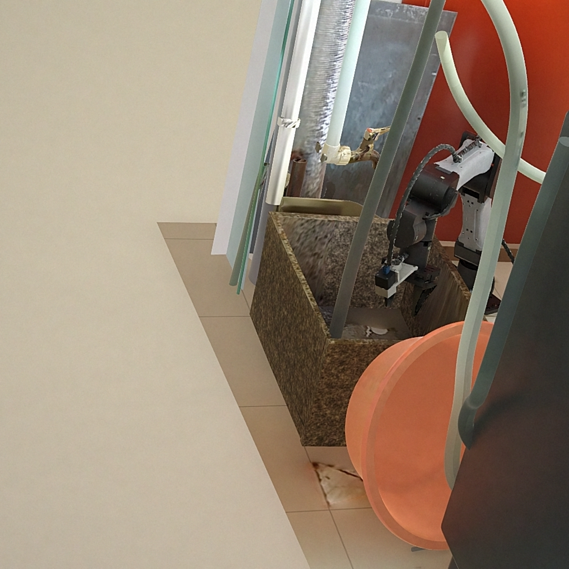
### Tell me which of the plumbing fitting at (347, 156) and the spot at (531, 433) sits nearer to the lens.
(A) the spot at (531, 433)
(B) the plumbing fitting at (347, 156)
A

### The spot at (292, 286) from the plumbing fitting at (347, 156), distance?
(A) 0.29 m
(B) 0.60 m
(C) 1.22 m
A

### Guess how far the spot at (443, 447) is from the lens.
(A) 5.10 m
(B) 0.95 m
(C) 1.66 m
(D) 2.91 m
D

